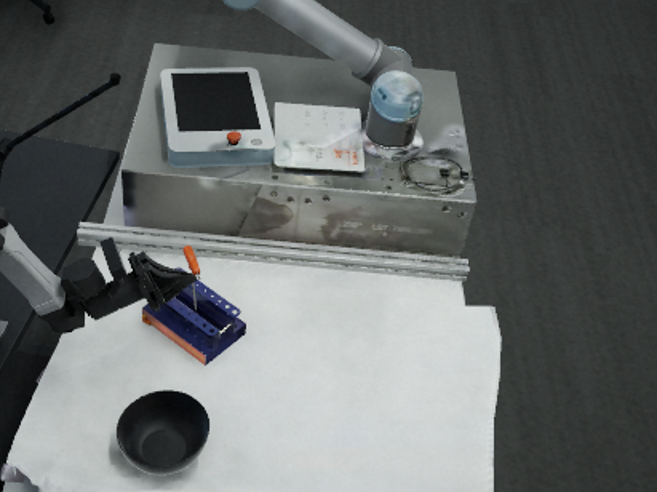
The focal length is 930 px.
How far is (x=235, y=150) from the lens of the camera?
202.7cm

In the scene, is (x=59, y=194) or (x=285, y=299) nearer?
(x=285, y=299)

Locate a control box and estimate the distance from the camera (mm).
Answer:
(222, 111), 2119 mm

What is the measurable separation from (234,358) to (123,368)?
22.5cm

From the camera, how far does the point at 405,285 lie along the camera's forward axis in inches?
83.50

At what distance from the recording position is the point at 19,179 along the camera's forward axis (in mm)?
2329

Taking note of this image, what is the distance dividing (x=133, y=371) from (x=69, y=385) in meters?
0.128

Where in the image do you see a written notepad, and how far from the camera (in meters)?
(299,136), 2.113 meters

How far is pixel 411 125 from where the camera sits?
6.875 feet

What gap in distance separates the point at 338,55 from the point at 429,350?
0.711 meters

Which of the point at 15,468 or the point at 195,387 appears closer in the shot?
the point at 15,468

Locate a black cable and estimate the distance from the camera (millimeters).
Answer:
(445,171), 2104 millimeters

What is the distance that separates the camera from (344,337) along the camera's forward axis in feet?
6.509

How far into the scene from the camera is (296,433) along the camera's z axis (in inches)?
70.51

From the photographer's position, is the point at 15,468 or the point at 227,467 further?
the point at 227,467

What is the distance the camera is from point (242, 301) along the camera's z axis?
6.661 ft

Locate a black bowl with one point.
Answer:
(175, 417)

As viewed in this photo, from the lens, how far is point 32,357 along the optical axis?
269.9cm

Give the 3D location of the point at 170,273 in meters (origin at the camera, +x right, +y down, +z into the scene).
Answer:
(-0.300, 0.053, 1.751)

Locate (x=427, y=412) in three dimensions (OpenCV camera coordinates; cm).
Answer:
(19.9, 33.5, 186.2)

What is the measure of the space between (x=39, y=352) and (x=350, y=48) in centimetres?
142.3
